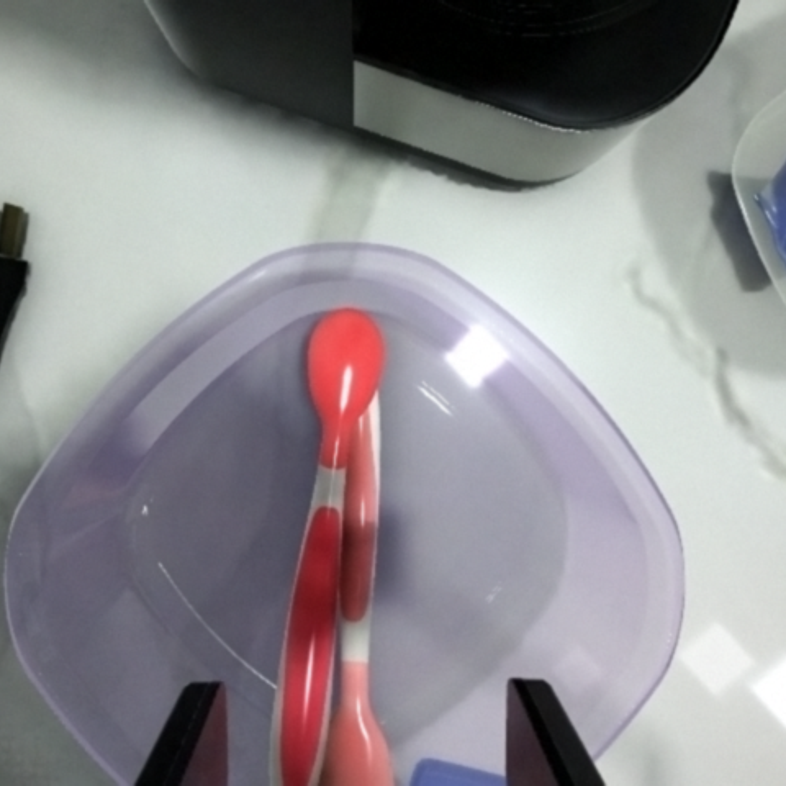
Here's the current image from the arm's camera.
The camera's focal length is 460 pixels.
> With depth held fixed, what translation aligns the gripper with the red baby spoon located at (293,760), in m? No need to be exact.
left by 0.02; down by 0.06
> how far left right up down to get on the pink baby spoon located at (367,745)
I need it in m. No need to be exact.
right by 0.00; down by 0.06
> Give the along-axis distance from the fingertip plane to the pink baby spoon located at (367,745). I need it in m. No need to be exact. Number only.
0.05
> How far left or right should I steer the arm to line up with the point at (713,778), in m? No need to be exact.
right by 0.14
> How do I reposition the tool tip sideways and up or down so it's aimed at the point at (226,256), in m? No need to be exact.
left by 0.05; up by 0.09
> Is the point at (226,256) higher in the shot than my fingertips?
yes
